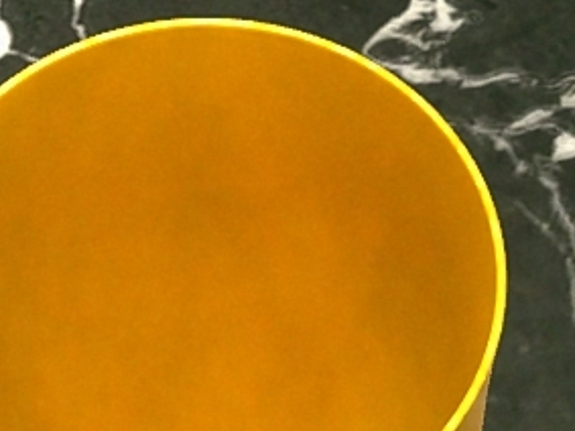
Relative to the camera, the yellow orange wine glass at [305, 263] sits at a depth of 55.6 centimetres.
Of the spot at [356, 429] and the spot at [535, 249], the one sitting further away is the spot at [535, 249].
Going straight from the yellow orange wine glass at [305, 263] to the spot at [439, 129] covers 6.0 centimetres.
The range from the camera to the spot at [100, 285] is 55.8 centimetres.
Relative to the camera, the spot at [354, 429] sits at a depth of 56.7 centimetres.
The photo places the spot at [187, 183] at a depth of 54.5 centimetres.
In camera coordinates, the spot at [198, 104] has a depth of 52.8 centimetres.
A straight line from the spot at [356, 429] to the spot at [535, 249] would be 12.6 centimetres long.
